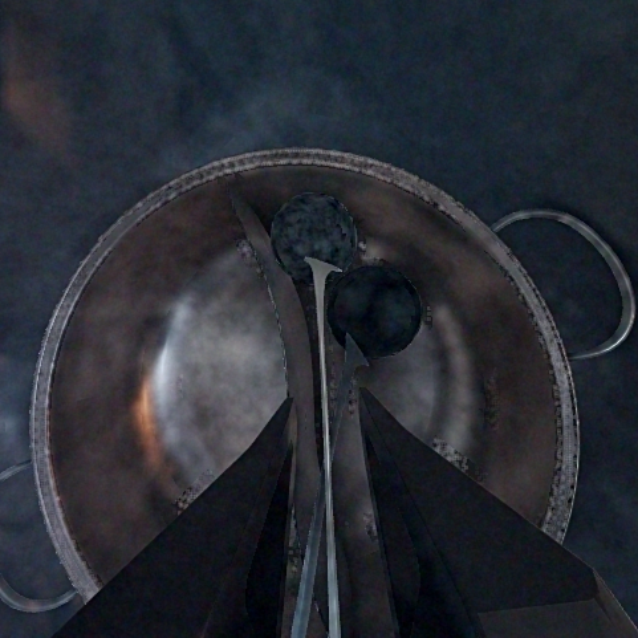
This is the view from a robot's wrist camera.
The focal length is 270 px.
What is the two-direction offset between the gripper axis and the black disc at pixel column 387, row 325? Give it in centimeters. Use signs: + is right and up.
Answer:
[+4.9, -2.0]
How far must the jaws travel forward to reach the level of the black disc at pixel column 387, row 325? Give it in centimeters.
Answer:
9.6
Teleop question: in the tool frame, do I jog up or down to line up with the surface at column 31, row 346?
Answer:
down
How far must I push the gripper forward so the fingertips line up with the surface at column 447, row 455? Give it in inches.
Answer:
1.9
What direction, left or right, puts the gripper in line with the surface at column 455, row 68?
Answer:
right
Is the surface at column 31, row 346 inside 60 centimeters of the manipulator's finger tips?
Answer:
yes
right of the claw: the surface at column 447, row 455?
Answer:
yes
